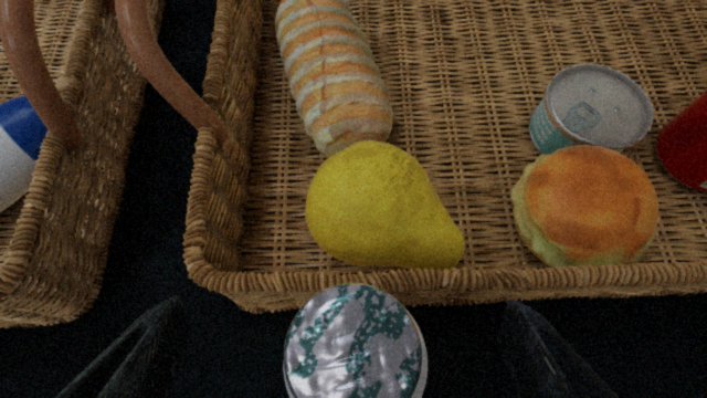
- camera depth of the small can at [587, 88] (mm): 241
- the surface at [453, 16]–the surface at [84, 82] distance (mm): 261
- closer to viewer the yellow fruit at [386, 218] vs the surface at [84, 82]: yellow fruit at [386, 218]
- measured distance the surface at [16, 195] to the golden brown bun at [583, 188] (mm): 318
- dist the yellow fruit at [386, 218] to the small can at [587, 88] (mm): 163
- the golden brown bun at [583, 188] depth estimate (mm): 194
